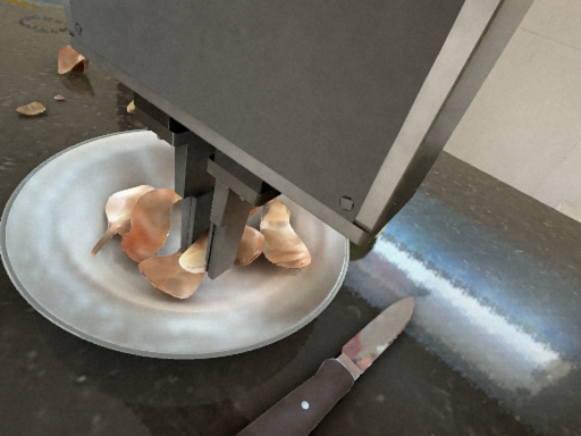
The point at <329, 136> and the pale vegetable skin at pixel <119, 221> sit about 20.1cm from each other.
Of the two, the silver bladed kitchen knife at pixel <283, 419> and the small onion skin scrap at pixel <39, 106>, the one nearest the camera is the silver bladed kitchen knife.
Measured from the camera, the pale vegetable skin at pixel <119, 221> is 24.2cm away.
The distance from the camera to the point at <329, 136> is 9.0cm.
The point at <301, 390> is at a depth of 18.5cm.
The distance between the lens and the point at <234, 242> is 17.5cm.
